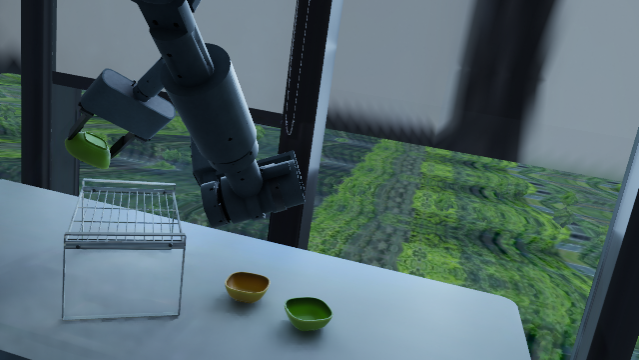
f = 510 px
Question: quick check: the yellow bowl at (249, 287) or the wire shelf at (175, 245) closer to cam?
Answer: the wire shelf

Question: quick check: the surface at (186, 2) or the green bowl at (315, 313) closer to cam?
Answer: the surface at (186, 2)

Question: quick check: the surface at (47, 321) or the surface at (157, 267) closer to cam?
Answer: the surface at (47, 321)

Question: How far back from the lens is the surface at (108, 113)?
Answer: 992 millimetres

Question: Does the gap between the lens and the surface at (45, 297) exceed 2000 millimetres?
Answer: no

Question: How far away from the viewer does the surface at (9, 268) sit?
Answer: 1097 millimetres

Question: So how far away from us is the surface at (353, 327) in this picture?
Answer: 1063 millimetres

